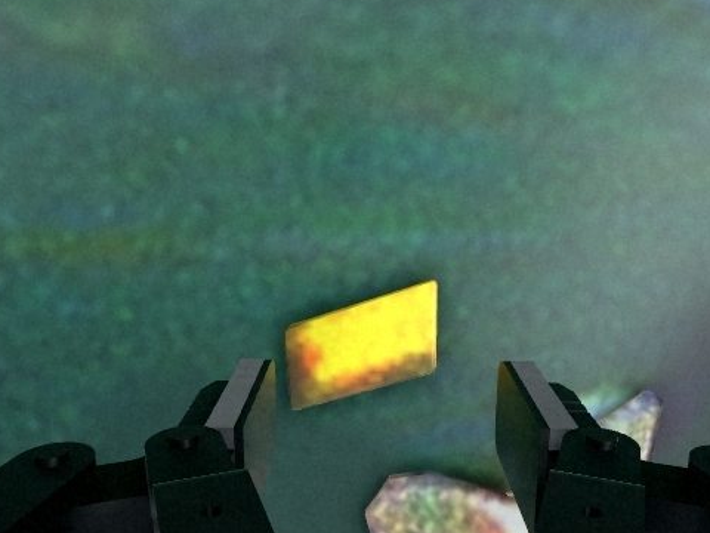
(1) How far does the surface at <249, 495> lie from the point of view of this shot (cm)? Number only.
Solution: 8.8
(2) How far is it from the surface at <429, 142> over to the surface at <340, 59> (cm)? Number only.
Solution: 3.7
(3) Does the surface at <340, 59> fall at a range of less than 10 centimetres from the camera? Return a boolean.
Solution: False
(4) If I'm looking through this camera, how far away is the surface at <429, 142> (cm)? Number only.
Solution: 22.4
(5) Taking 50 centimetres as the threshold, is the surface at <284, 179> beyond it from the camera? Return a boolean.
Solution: False
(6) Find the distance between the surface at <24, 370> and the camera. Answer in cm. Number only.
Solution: 23.6
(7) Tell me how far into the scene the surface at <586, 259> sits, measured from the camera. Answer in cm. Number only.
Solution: 22.7
